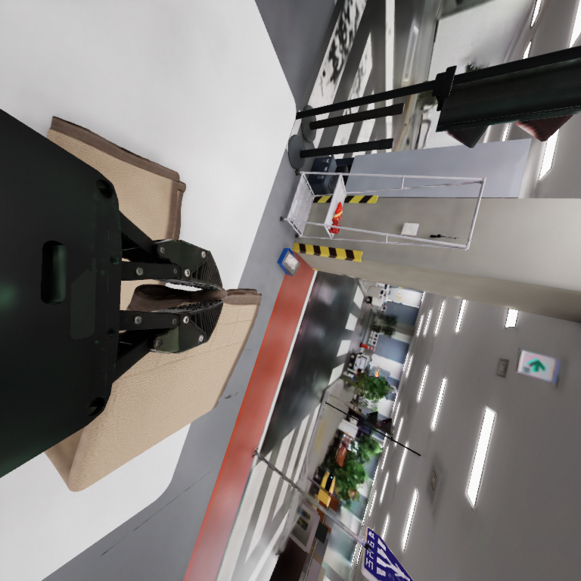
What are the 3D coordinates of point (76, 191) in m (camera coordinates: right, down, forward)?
(-0.061, -0.028, 0.055)

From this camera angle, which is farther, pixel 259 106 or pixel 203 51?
pixel 259 106

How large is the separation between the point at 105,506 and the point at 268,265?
5.745ft

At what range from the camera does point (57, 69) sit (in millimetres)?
235

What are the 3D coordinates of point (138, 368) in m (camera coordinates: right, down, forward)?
(-0.129, 0.066, 0.166)

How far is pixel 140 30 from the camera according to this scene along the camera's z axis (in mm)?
286

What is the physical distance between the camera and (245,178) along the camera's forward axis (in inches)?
20.06

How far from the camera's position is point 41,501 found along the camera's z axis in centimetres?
31.9

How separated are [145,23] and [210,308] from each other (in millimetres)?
456

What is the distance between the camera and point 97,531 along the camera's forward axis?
40.6 cm

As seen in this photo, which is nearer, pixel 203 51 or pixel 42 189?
pixel 42 189

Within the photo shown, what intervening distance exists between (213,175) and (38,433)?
496 millimetres

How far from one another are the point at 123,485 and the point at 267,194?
798 millimetres

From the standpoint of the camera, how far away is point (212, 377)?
262 millimetres

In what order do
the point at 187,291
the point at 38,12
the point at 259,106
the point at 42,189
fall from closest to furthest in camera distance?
the point at 42,189
the point at 187,291
the point at 38,12
the point at 259,106

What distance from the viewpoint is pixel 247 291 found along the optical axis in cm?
26.3

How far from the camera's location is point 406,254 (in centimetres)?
177.9
